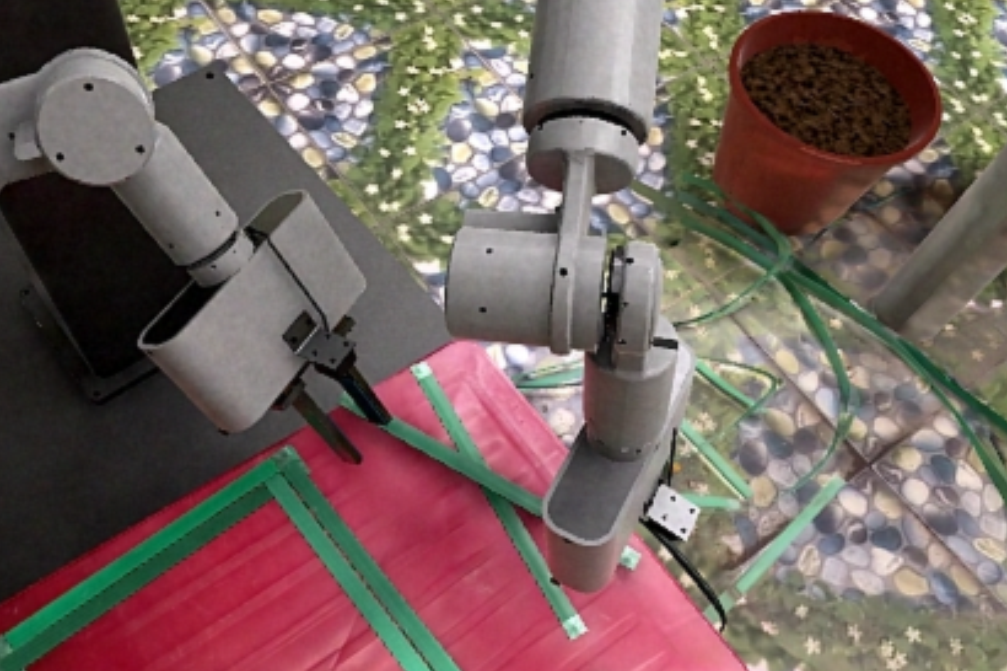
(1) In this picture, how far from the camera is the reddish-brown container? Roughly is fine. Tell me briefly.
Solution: The reddish-brown container sits about 1.42 m away.
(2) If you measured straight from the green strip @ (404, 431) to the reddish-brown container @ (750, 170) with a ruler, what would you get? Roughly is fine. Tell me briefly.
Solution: Best guess: 0.90 m.
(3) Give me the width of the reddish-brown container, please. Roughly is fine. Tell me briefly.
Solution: 0.30 m
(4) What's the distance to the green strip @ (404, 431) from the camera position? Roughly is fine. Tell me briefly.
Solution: Close to 0.76 m.
